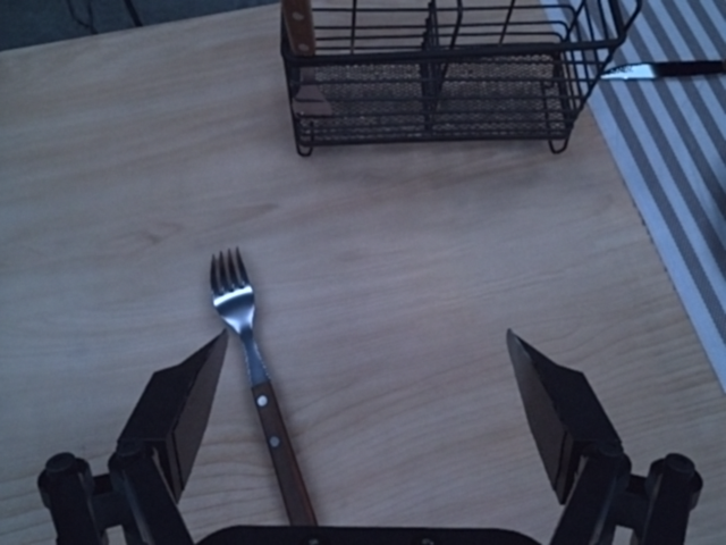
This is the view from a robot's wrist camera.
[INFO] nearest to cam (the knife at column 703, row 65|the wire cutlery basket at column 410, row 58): the wire cutlery basket
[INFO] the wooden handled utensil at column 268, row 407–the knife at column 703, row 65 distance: 45 cm
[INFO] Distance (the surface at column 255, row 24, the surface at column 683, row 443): 46 cm
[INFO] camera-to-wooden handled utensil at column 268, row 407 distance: 38 cm
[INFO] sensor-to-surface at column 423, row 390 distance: 41 cm
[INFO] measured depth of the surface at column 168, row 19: 129 cm
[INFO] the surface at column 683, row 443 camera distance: 40 cm
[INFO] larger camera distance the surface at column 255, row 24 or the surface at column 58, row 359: the surface at column 255, row 24
